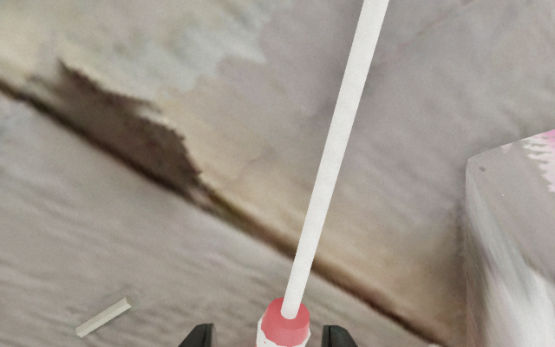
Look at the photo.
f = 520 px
Input: Can you see whether the surface at 548,225 or the surface at 287,291 is farther from the camera?
Output: The surface at 287,291 is the more distant one.
Input: At what distance from the camera does the pale rod at 112,309 appear?
Output: Estimated at 113 millimeters.
Input: How far would I have to move to get from the surface at 287,291 to the pale rod at 112,309 in a straight line?
Output: Straight line: 39 millimeters.
Input: What's the depth of the surface at 519,207 in this frame?
Output: Maybe 94 millimeters.
Input: How much is the distance from the surface at 354,44 to the surface at 548,225?
Output: Around 45 millimeters, point to point.
